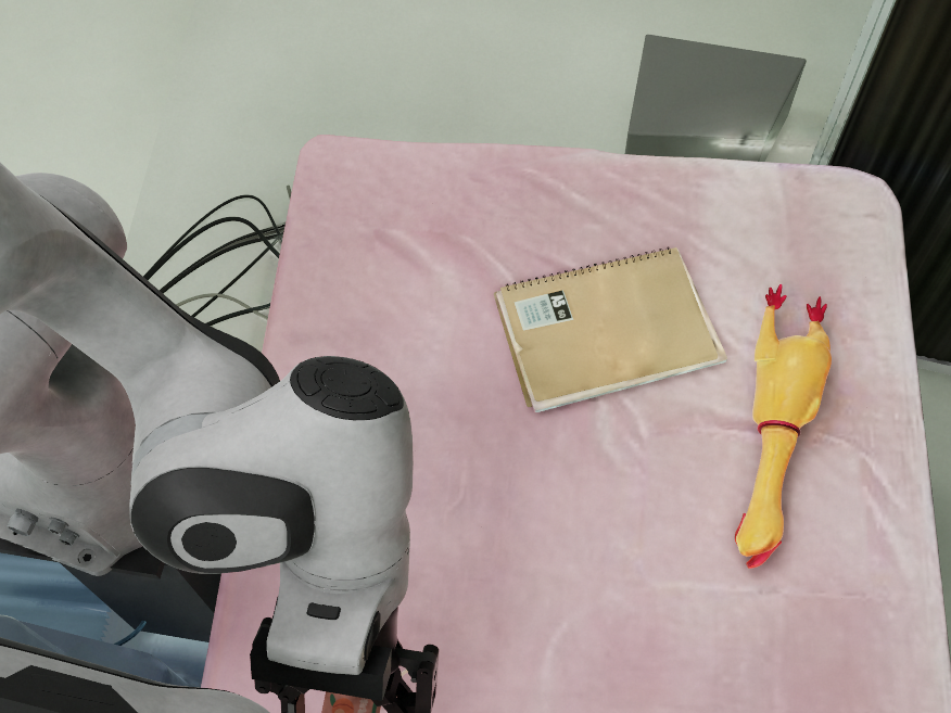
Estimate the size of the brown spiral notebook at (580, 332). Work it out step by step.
Real size ≈ 21.9 cm
Edge pixels: (510, 351), (701, 300)
Size in pixels = √((701 − 510)² + (351 − 300)²) = 198 px
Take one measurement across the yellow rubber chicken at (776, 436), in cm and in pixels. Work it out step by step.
Real size ≈ 25.2 cm
Edge pixels: (750, 568), (797, 335)
Size in pixels = √((797 − 750)² + (568 − 335)²) = 238 px
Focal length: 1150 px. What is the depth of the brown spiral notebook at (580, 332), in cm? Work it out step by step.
Depth = focal length × real size / size in pixels = 1150 × 21.9 / 198 = 127.2 cm
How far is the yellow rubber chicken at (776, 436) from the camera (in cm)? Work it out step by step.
Depth = focal length × real size / size in pixels = 1150 × 25.2 / 238 = 121.8 cm
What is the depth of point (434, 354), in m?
1.238
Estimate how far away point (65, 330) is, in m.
0.729
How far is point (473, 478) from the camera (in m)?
1.177
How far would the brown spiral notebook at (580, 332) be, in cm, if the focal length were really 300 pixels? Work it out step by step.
Depth = focal length × real size / size in pixels = 300 × 21.9 / 198 = 33.2 cm
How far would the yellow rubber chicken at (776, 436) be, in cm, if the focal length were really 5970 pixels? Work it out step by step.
Depth = focal length × real size / size in pixels = 5970 × 25.2 / 238 = 632.1 cm
